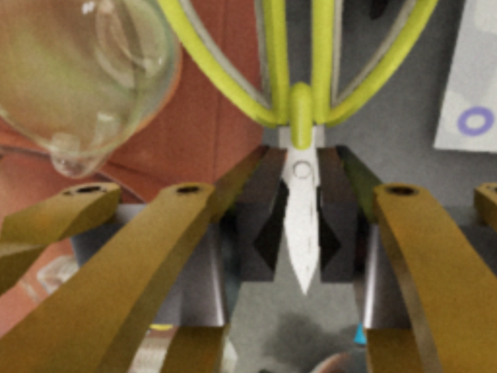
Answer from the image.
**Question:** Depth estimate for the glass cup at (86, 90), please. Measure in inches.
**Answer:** 8.7 in.

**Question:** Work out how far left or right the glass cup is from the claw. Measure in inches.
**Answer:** Left: 5.8 in.

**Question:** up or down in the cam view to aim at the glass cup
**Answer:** Up.

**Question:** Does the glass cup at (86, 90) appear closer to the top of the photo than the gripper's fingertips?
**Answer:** Yes.

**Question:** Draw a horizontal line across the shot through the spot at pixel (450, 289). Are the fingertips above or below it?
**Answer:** Above.

